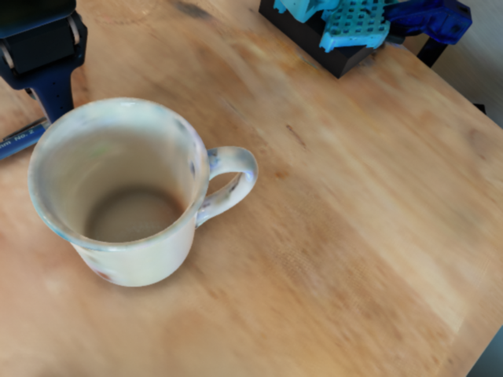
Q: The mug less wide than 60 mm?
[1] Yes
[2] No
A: [2]
